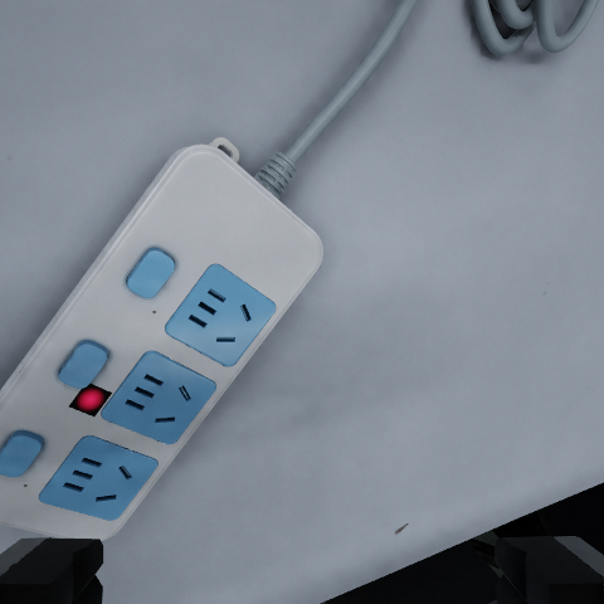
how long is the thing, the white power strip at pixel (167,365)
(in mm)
Estimated 182 millimeters.
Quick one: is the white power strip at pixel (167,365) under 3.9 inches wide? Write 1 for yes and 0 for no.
1
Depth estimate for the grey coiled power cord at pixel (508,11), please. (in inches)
7.1 inches or so.
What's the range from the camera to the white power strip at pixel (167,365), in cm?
16.0 centimeters.
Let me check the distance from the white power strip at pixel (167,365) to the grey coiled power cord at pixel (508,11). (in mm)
Just about 217 millimeters.
